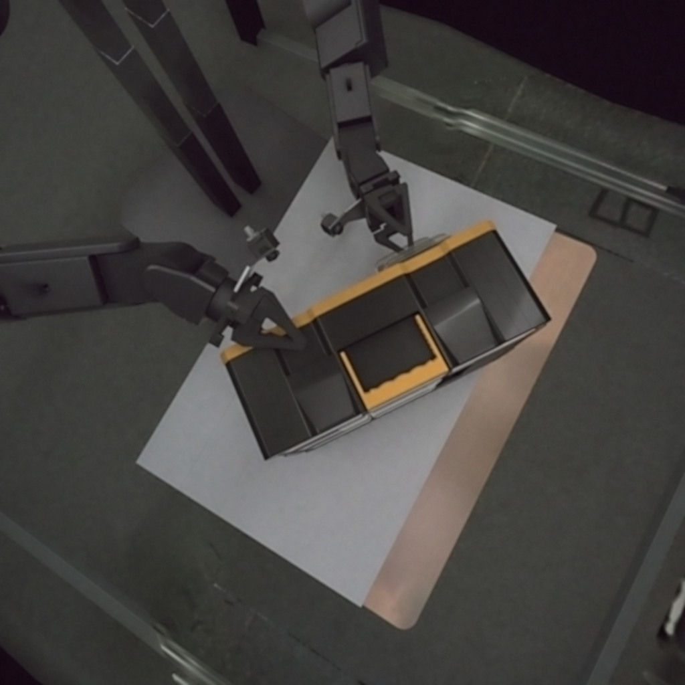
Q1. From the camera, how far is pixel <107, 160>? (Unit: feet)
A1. About 5.8 ft.

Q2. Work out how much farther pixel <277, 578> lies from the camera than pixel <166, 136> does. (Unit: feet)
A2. It's 1.2 ft farther away.

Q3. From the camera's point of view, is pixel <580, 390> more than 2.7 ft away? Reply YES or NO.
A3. YES

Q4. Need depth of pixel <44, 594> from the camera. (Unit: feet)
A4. Estimated at 4.8 ft.

